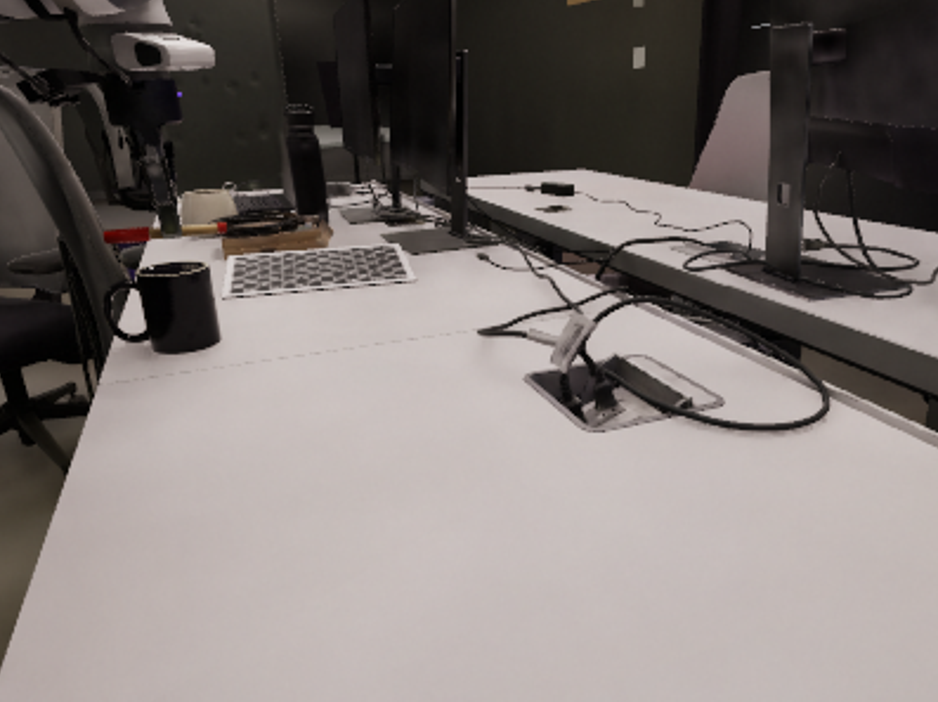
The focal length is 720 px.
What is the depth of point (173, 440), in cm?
65.4
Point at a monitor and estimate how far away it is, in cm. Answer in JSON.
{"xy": [856, 3], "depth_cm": 96.7}
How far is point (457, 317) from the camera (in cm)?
99.5
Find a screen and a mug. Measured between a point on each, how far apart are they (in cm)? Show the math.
Screen: at (360, 98), depth ≈ 161.6 cm
Mug: at (173, 296), depth ≈ 85.1 cm
Offset across the image ≈ 50.8 cm
Depth offset = 161.6 − 85.1 = 76.5 cm
Straight-line distance = √(offset across the image² + depth offset²) = √(50.8² + 76.5²) = 91.8 cm
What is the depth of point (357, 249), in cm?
132.1
